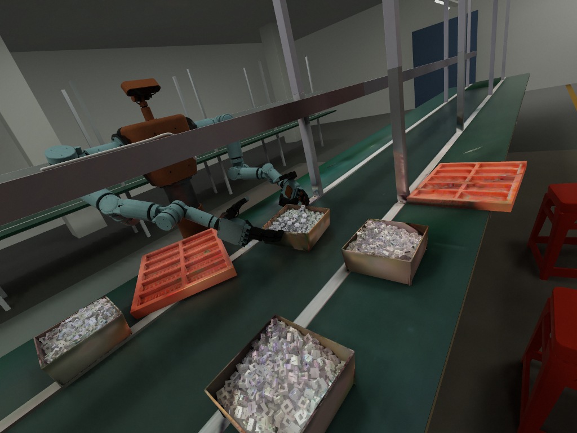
dist the cardboard box @ column 301, row 240 to point column 485, row 127? Roughly is fine.
About 1.82m.
Distance between point column 406, row 385 and point column 167, row 259 please
Roughly is fine.
About 1.01m.
I need to know if the cardboard box @ column 301, row 240 is closer than 0.7m to the camera.
No.
whats closer to the camera point column 440, row 251 or point column 406, row 385
Point column 406, row 385.
Depth order question: does point column 352, row 431 come after point column 26, row 356 going away from the camera?
No.
What is the depth separation between point column 167, row 259 and point column 485, row 127, the farther of the two? Roughly is fine.
About 0.77m.
Work out how far point column 151, row 418 is from the camera's viewpoint. Roughly is fine.
About 0.55m.
